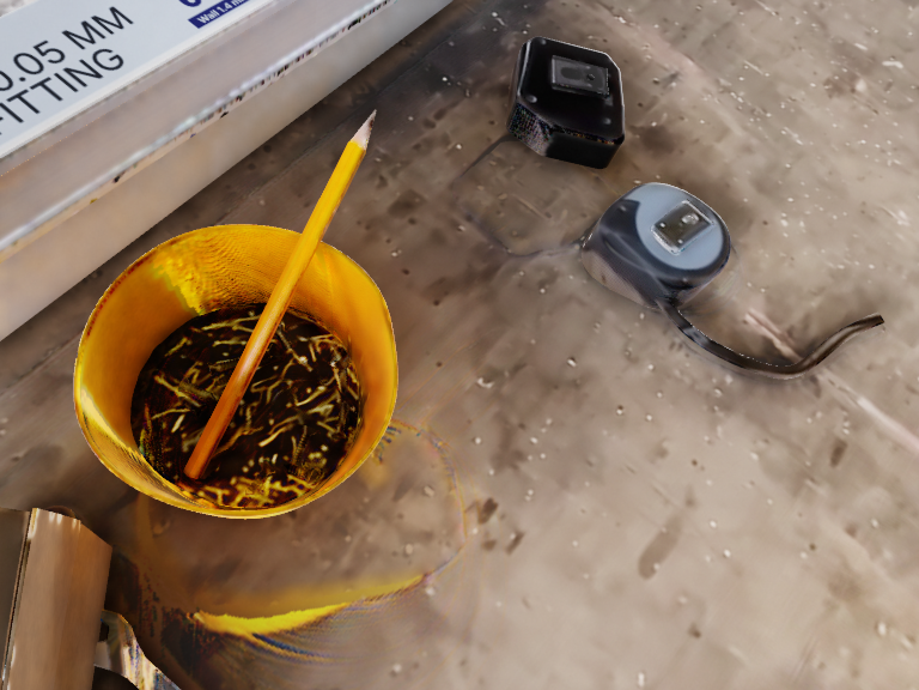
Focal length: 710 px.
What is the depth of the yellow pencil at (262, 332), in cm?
28.7
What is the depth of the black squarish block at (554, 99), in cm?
43.9
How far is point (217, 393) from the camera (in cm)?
31.4
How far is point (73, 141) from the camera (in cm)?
26.2
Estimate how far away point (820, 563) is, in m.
0.379
